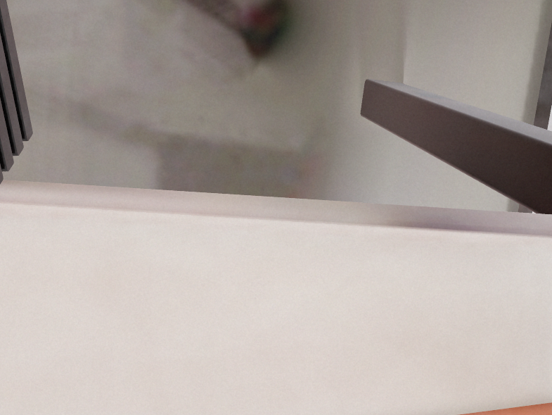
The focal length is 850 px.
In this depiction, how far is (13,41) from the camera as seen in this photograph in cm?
10.0

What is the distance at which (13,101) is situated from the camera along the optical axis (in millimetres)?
99

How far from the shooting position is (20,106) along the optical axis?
102mm

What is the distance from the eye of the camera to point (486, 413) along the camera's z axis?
0.466ft
